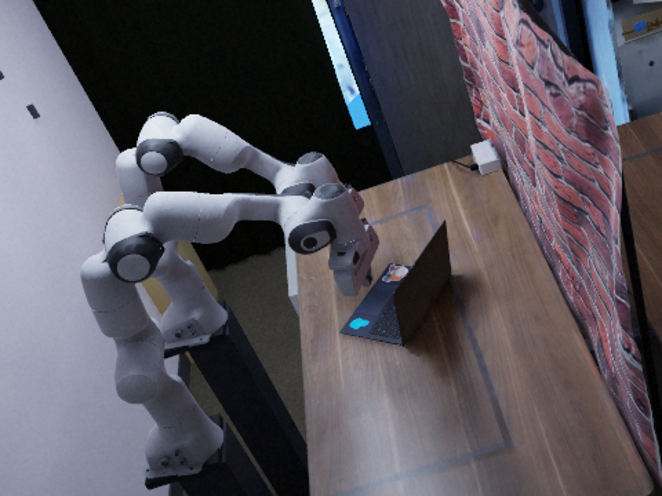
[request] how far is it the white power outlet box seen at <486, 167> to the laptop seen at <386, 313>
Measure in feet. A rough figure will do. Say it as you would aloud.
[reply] Two feet
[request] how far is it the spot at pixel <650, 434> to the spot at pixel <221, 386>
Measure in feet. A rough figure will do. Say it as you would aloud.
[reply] Five feet
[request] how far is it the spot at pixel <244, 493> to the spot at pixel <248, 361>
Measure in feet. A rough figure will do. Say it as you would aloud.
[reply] Two feet
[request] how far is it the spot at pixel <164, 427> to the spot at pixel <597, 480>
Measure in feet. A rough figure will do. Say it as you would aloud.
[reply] Three feet
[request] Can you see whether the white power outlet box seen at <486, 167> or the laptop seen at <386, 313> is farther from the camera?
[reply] The white power outlet box
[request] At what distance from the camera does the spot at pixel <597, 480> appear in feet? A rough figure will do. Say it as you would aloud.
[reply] Six feet
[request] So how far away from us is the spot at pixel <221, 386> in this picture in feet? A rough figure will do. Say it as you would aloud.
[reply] Nine feet
